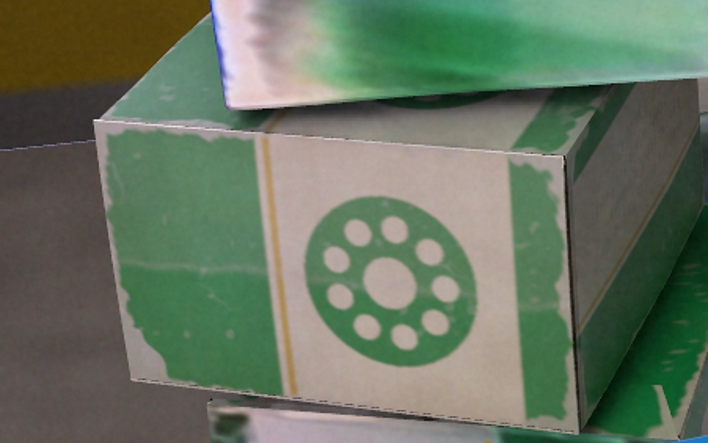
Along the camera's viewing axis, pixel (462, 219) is 12.3 inches out.
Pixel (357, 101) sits 12.8 inches from the camera.
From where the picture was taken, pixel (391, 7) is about 12.3 inches away.
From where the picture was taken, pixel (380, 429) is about 13.2 inches away.
